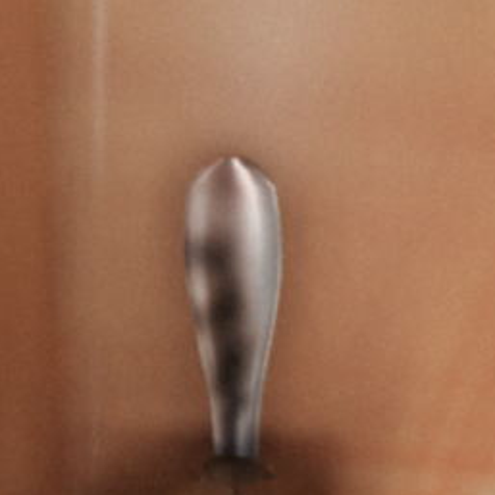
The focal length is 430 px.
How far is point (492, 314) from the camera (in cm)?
8.9
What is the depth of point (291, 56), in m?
0.070
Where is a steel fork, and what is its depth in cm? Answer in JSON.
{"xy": [230, 199], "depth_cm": 7.1}
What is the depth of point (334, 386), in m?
0.097
